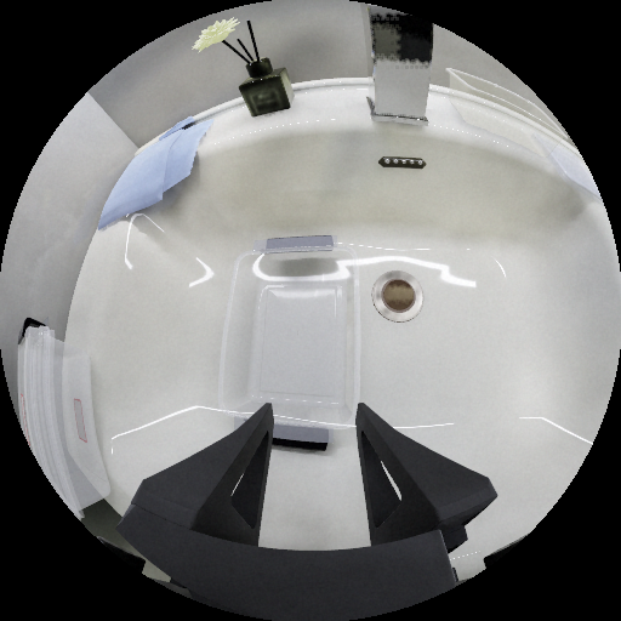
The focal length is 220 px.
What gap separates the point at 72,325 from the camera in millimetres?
143

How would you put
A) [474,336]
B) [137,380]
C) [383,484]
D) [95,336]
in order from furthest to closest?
1. [474,336]
2. [137,380]
3. [95,336]
4. [383,484]

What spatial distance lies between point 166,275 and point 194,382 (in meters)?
0.12

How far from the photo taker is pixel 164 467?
0.13 metres

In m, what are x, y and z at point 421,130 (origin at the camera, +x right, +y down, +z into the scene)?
(0.097, -0.157, 0.123)

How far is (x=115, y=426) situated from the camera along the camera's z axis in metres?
0.13

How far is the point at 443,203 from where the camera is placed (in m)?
0.18

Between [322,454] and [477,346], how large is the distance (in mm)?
200

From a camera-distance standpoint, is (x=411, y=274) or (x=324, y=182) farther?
(x=411, y=274)

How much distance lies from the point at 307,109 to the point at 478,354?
0.31 meters

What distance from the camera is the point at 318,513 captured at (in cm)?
10.8

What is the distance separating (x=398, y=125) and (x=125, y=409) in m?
0.37

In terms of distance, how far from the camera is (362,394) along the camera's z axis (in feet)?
0.66

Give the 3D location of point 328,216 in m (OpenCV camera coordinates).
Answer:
(0.020, -0.108, 0.230)

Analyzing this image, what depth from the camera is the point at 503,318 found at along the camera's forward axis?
186 millimetres

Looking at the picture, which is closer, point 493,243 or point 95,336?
point 95,336

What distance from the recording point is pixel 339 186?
192mm
